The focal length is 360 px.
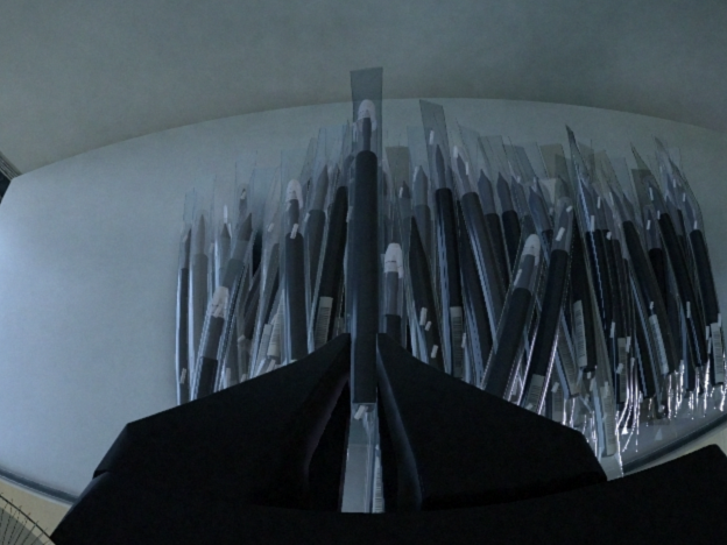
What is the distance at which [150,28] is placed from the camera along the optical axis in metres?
0.172

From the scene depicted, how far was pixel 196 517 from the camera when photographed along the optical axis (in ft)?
0.076

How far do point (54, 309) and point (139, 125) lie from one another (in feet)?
0.528

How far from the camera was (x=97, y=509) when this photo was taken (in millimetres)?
22

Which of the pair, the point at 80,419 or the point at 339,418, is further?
the point at 80,419

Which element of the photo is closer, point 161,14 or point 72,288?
point 161,14

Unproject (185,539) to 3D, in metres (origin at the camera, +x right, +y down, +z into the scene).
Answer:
(-0.015, 0.022, 0.022)

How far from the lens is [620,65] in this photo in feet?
0.699

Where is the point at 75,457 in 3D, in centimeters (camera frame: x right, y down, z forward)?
(-17.0, 10.8, 14.7)

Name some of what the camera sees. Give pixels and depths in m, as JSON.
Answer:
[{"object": "black pen", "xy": [369, 257], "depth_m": 0.114}]

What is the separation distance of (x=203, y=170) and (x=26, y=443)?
0.228 meters

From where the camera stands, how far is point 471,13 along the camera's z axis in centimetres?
18.8

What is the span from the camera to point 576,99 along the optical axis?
0.832 ft

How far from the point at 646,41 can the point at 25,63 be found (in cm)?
48.3

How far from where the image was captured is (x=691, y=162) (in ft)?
0.758

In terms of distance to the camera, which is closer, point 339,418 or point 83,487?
point 339,418

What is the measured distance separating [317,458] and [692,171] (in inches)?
14.52

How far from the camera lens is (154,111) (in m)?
0.237
